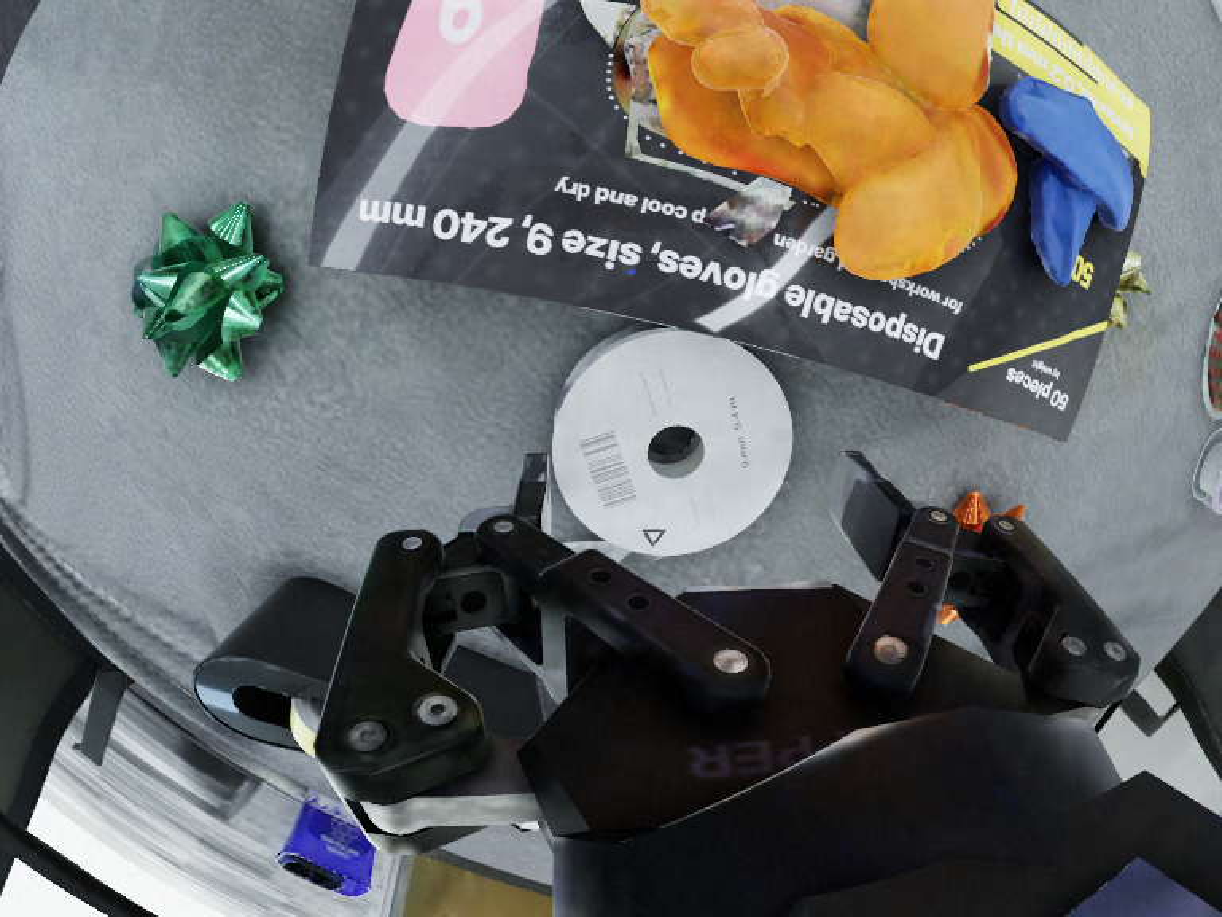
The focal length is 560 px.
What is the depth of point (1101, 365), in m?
0.196
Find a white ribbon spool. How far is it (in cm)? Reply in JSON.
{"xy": [619, 389], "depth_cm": 17.5}
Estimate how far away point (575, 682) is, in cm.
10.0
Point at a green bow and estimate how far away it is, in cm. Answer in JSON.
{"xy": [210, 284], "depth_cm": 14.5}
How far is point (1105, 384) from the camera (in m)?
0.201
